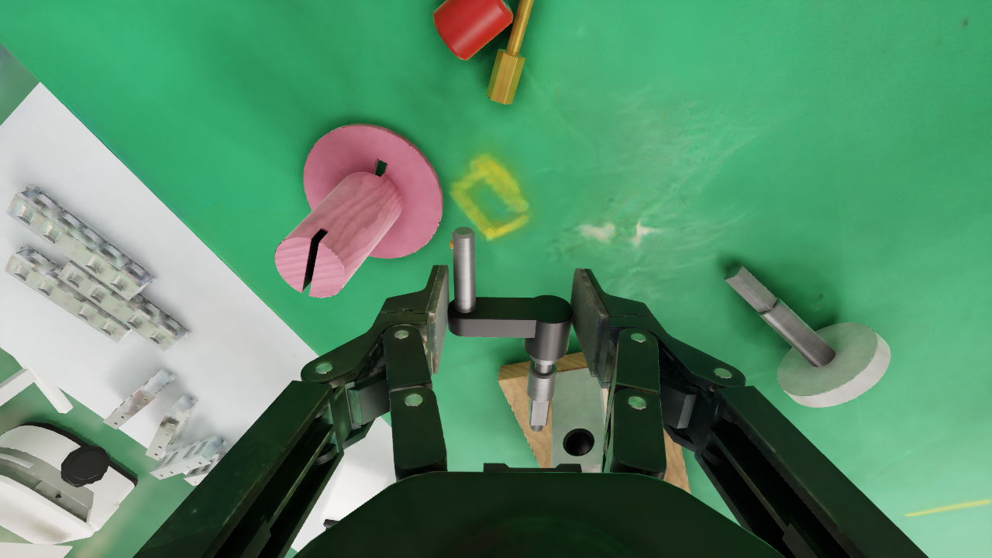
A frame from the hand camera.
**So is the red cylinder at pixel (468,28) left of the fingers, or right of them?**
Left

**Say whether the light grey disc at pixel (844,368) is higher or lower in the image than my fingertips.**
Lower

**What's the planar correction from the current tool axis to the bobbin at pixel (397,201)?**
Left 5.2 cm, then up 1.9 cm

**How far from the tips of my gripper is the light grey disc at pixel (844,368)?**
16.0 cm

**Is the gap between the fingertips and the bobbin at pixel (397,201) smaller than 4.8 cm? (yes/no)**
No

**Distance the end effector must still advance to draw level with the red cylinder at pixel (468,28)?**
2.8 cm

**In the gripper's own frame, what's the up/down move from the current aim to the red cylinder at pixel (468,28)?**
Up 8.9 cm

